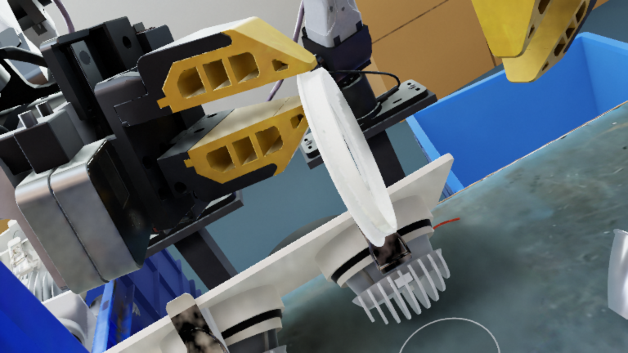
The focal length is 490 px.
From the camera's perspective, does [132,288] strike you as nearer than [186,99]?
No

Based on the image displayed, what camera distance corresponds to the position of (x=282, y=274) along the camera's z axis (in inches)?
15.37

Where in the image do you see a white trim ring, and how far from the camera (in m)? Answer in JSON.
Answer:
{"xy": [361, 197], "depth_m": 0.192}

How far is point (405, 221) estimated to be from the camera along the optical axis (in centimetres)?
36.3

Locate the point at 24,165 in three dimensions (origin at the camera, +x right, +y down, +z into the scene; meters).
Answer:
(-0.094, -0.004, 0.160)

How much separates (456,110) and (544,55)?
2.941 ft

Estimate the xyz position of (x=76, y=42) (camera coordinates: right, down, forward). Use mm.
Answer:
(-98, -55, 203)

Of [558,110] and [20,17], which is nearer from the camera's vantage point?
[20,17]

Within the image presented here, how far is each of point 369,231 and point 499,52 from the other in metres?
0.127

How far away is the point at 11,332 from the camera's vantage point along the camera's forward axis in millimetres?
78

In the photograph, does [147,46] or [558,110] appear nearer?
[147,46]

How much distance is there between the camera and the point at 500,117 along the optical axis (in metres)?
1.166

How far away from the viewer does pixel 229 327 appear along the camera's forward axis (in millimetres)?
355

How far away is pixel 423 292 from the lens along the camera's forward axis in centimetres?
35.8

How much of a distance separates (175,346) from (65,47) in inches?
9.31

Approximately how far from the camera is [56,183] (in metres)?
0.151

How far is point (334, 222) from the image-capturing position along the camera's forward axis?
34.2cm

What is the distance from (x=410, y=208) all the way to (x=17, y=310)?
313mm
